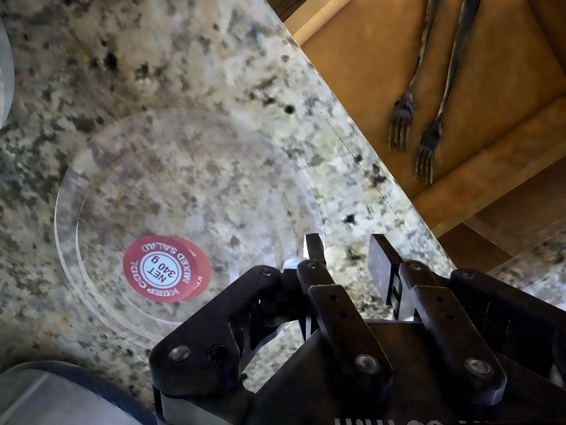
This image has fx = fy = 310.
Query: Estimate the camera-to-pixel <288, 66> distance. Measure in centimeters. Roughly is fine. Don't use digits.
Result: twenty-one centimetres
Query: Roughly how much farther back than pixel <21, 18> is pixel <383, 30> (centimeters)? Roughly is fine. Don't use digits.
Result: fourteen centimetres
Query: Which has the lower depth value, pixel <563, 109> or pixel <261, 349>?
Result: pixel <261, 349>
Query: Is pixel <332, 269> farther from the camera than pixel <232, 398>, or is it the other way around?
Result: pixel <332, 269>
